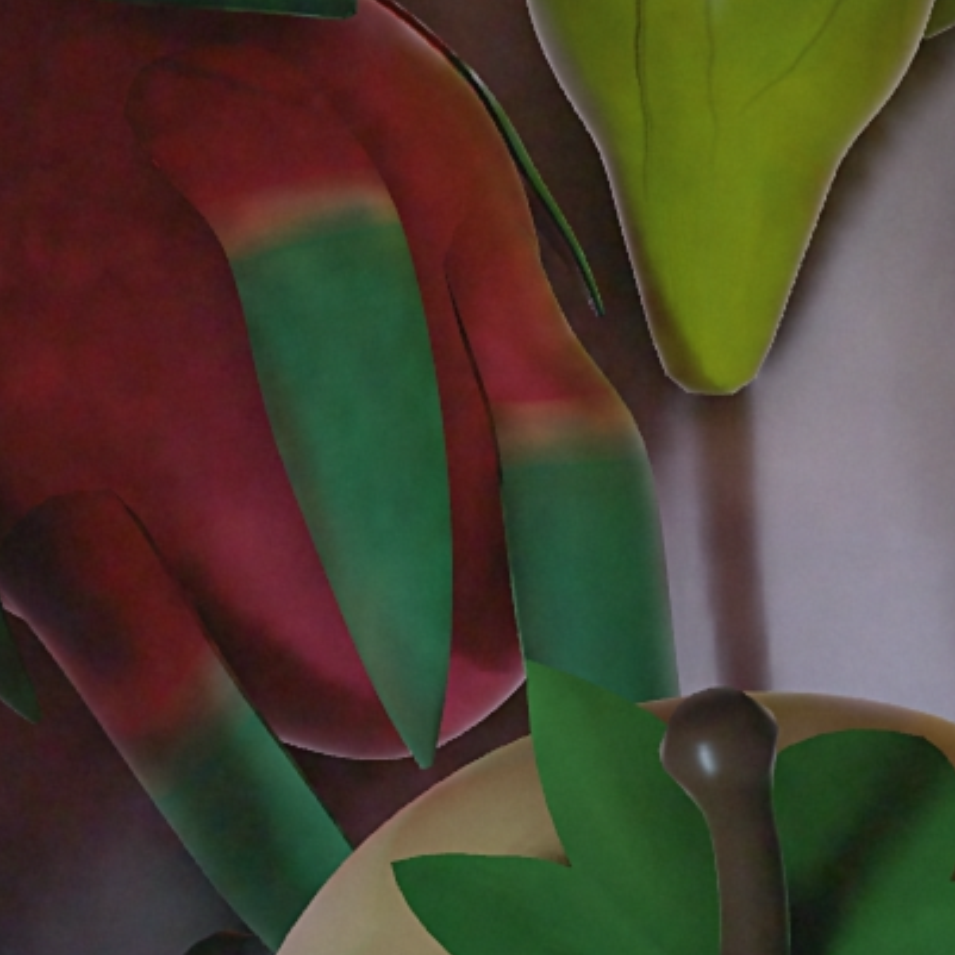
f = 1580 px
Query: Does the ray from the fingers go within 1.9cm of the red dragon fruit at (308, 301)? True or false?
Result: false
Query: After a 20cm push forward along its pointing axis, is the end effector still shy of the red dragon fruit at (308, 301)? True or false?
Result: false
